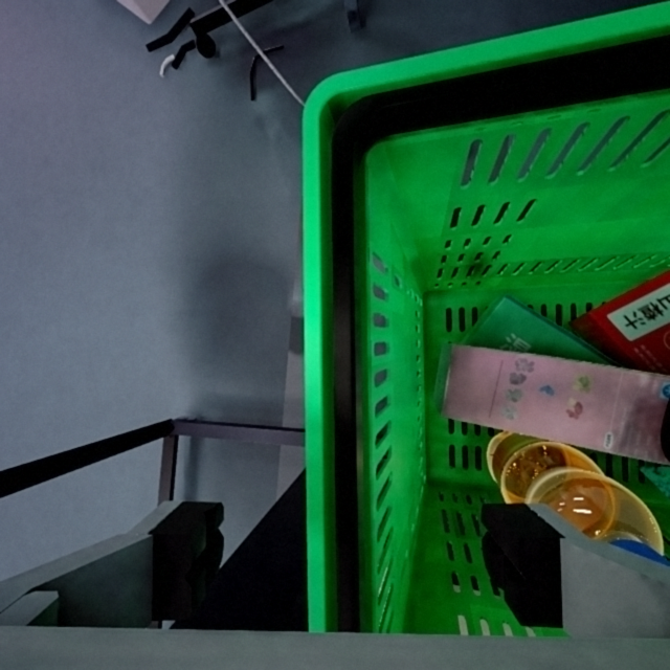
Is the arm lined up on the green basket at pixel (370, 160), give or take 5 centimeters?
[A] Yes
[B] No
B

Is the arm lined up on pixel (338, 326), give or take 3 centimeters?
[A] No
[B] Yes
A

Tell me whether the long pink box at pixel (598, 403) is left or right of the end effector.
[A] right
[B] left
A

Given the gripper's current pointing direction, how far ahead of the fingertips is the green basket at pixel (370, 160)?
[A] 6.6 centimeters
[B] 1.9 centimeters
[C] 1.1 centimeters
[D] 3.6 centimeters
D

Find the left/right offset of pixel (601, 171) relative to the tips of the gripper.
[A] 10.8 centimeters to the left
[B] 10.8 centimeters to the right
B

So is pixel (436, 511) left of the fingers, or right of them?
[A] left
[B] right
B

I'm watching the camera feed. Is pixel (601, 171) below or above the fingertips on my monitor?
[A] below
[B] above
B

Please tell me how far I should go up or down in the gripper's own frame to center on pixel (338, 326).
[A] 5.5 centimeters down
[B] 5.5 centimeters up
B

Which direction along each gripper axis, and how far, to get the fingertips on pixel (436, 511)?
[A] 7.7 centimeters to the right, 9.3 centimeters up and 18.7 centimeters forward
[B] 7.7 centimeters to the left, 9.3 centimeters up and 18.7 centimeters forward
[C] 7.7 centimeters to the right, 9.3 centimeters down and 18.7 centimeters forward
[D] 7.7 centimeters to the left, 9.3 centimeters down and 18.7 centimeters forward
C

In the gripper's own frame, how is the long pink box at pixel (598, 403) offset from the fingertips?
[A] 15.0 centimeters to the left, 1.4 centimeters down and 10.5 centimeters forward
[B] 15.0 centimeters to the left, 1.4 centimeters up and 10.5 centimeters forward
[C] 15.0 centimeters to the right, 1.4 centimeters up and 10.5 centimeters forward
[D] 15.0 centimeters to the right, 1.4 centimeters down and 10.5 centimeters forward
C

